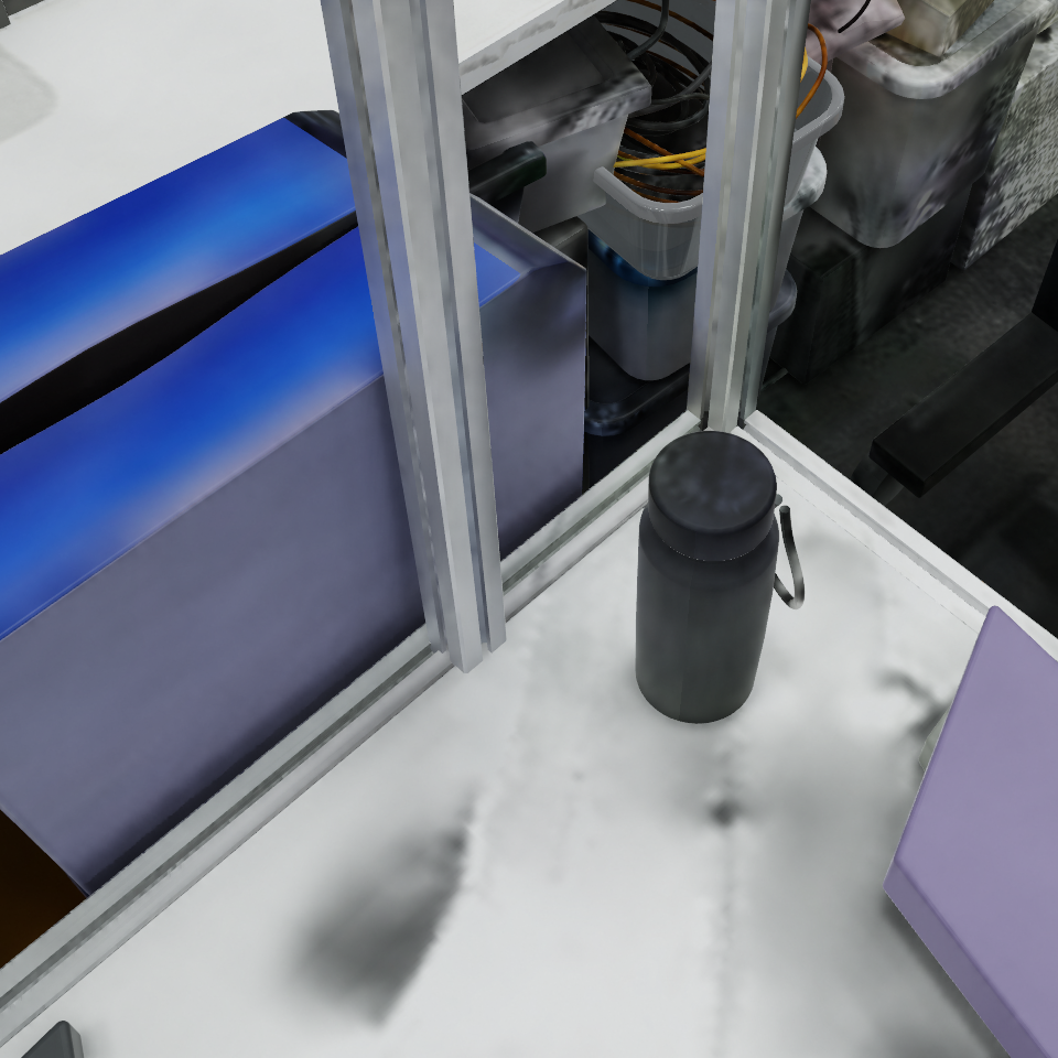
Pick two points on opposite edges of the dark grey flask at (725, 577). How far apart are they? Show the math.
Actual size ≈ 9.7 cm
Edge pixels: (637, 576), (803, 579)
Size in pixels = √((803 - 637)² + (579 - 576)²) = 166 px
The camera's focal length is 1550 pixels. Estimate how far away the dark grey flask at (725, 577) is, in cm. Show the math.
Depth = focal length · actual size / size in pixels = 1550 · 9.7 / 166 = 90.6 cm
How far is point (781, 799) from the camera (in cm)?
97.6
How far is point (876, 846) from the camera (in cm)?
96.2
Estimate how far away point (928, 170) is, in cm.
187.2
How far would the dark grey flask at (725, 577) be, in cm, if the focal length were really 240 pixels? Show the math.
Depth = focal length · actual size / size in pixels = 240 · 9.7 / 166 = 14.0 cm
